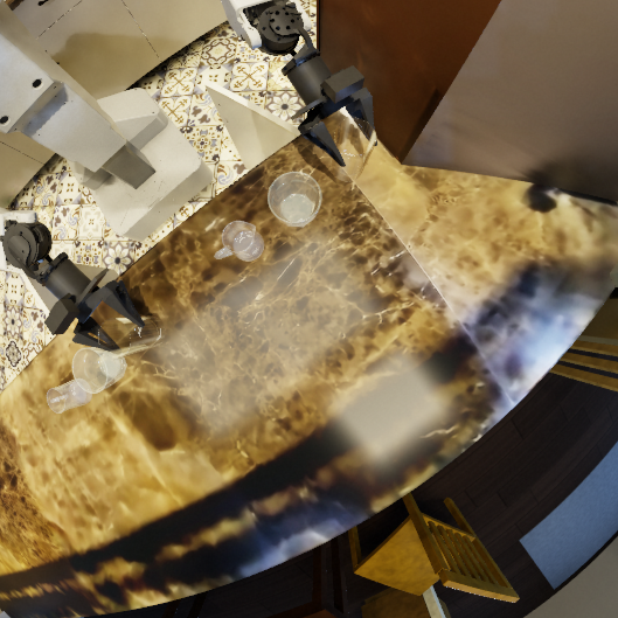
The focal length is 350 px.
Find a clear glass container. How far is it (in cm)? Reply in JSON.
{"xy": [76, 396], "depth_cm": 51.5}
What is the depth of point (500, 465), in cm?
140.5
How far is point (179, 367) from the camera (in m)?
0.56
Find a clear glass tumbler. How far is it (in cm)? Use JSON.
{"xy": [284, 193], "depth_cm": 55.1}
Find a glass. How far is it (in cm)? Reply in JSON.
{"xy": [363, 138], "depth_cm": 49.7}
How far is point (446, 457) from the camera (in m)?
0.52
